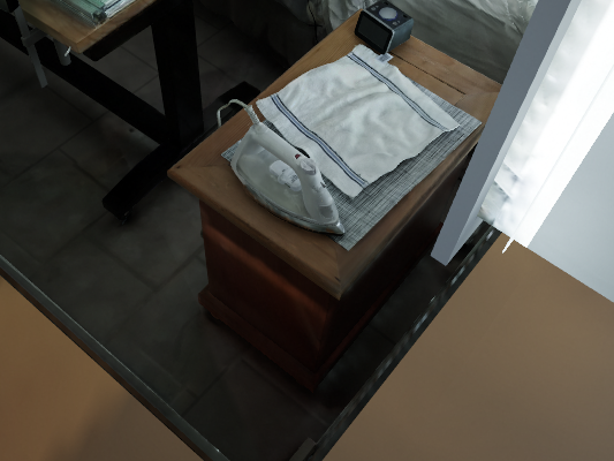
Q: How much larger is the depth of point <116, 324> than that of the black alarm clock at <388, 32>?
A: 0.31 m
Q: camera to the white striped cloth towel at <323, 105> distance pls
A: 1.41 m
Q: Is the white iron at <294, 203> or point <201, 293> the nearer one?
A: the white iron at <294, 203>
